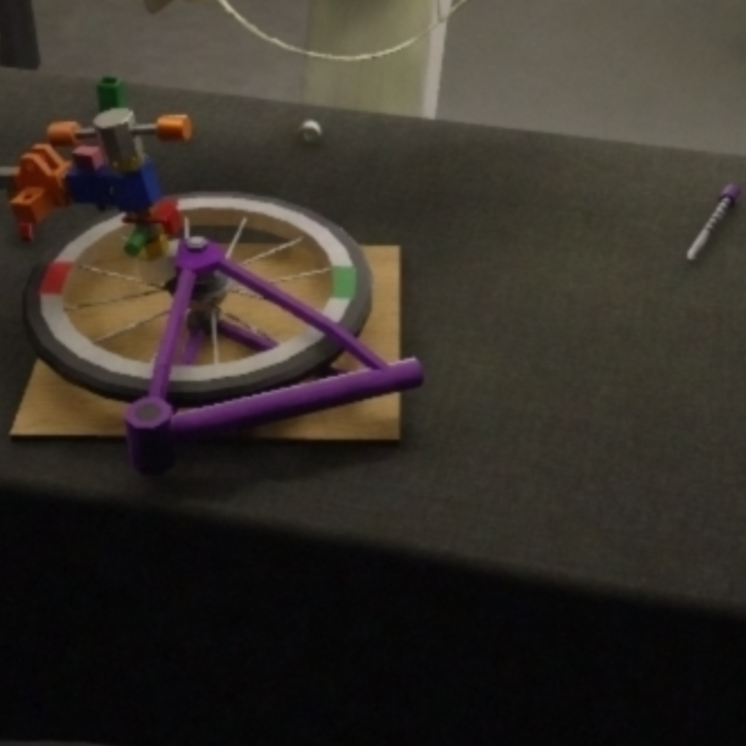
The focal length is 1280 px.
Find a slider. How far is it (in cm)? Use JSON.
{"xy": [39, 188], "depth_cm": 99.5}
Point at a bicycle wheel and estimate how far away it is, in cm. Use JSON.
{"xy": [163, 321], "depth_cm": 105.0}
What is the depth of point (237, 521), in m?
0.881
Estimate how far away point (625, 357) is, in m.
1.035
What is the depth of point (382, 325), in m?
1.049
